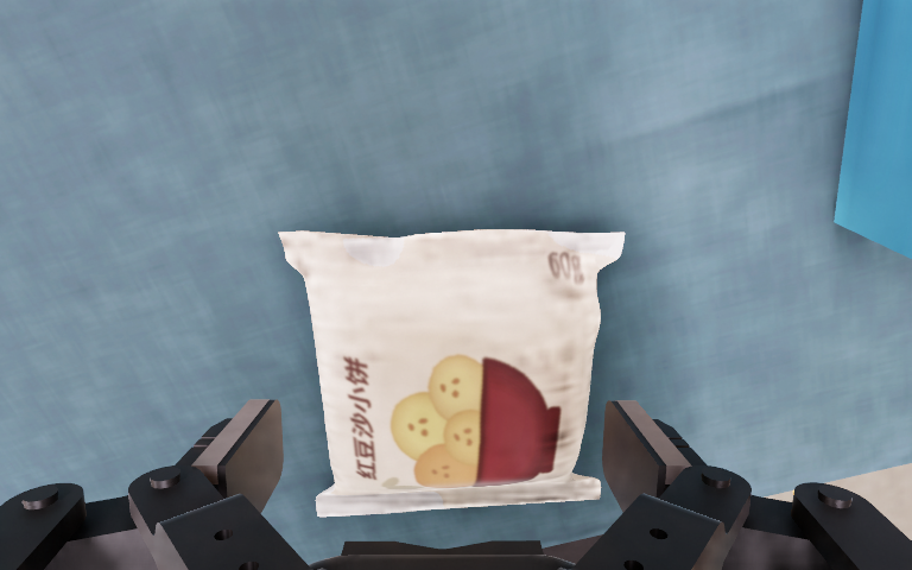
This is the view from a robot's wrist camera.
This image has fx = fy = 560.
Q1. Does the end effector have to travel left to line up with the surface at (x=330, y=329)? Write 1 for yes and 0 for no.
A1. 1

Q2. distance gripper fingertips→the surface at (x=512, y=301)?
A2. It's 3.9 cm.

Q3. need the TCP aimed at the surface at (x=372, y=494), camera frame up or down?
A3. Looks like down.

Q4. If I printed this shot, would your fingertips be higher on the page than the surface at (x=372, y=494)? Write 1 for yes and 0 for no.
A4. 1.

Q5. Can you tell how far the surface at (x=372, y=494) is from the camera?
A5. 19.2 cm, roughly.

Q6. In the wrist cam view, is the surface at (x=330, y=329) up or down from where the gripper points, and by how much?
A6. Target offset 2.5 cm up.

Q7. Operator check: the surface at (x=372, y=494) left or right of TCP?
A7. Left, I think.

